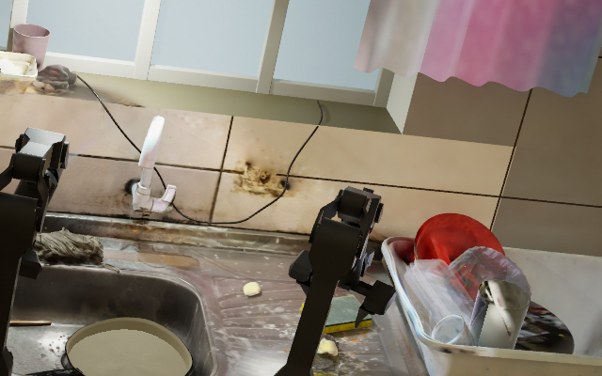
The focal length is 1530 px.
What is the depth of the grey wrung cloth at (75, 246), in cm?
300.7
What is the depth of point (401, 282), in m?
2.830
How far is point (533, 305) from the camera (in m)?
2.984
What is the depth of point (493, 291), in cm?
277.1
